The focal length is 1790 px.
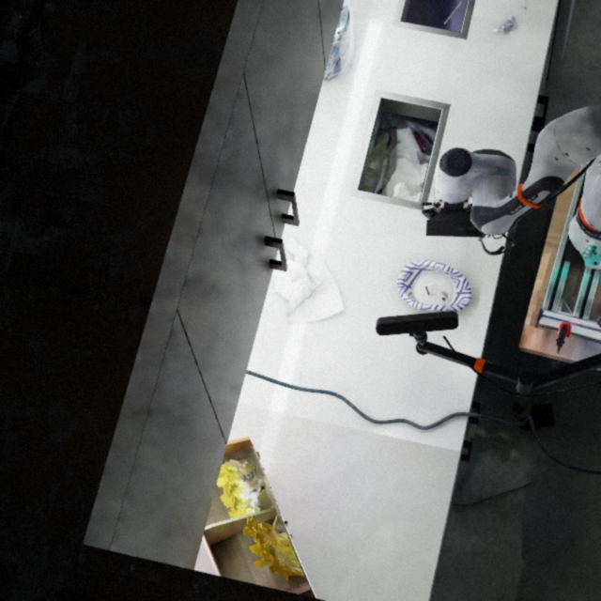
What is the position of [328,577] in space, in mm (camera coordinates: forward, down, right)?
(4018, 620, 62)

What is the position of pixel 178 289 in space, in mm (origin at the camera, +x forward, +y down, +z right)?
(2747, -17, -186)

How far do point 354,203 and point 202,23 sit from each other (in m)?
1.441

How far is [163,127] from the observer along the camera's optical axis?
2.869 m

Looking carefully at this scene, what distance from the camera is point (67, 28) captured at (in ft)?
9.648

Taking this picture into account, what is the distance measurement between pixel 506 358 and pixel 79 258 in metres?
2.461

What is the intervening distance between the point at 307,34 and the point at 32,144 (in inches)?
30.31

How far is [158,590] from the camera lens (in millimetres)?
2615

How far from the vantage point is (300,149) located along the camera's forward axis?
365.0cm

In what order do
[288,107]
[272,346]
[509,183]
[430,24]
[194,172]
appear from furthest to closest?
[430,24], [272,346], [509,183], [288,107], [194,172]

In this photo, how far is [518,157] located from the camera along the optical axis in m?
4.340

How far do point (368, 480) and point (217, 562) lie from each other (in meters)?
0.481

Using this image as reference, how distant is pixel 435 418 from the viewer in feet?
13.547

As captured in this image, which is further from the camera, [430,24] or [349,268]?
[430,24]

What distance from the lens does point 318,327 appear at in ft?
13.850

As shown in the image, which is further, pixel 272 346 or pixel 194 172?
pixel 272 346

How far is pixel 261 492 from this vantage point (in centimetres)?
376.0

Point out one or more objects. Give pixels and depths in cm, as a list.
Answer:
- yellow packets [271, 540]: 369.5 cm
- grey panel [230, 311]: 323.6 cm
- patterned dish [412, 276]: 423.7 cm
- crumpled white paper [311, 293]: 424.0 cm
